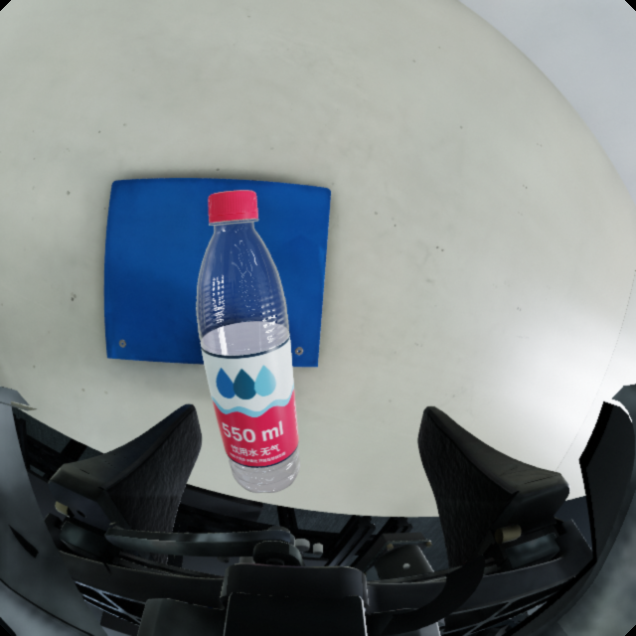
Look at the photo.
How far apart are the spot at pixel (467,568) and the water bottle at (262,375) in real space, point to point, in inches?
7.1 in
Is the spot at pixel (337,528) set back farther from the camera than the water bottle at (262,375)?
Yes
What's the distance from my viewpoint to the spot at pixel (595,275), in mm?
355 mm
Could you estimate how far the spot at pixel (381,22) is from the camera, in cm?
21.4 cm
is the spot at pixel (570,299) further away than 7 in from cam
Yes
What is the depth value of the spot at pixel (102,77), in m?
0.175 m
